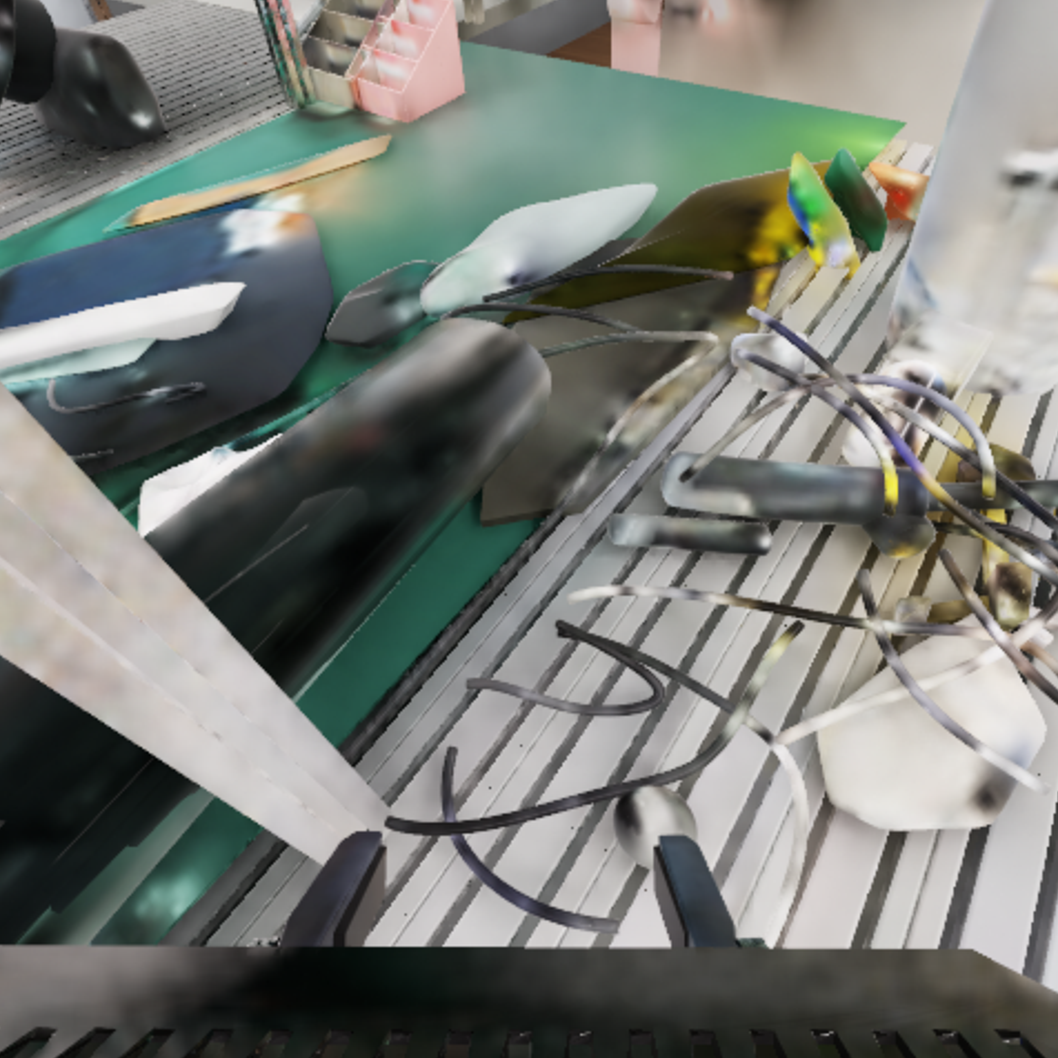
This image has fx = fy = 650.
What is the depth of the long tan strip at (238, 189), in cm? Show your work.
Physical size ≈ 30.9 cm
Edges: (102, 229), (386, 146)
Apparent size = √((386 − 102)² + (229 − 146)²) = 296 px
Depth = focal length × physical size / apparent size = 650 × 30.9 / 296 = 67.9 cm
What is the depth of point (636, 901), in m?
0.264
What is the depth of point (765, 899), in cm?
26.1
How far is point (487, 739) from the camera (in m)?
0.310
